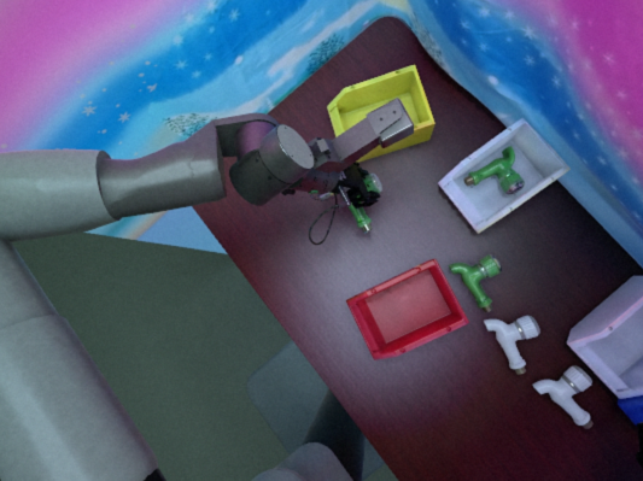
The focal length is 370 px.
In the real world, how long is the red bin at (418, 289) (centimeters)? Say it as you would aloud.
Eighteen centimetres
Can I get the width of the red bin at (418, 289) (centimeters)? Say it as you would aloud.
Twelve centimetres
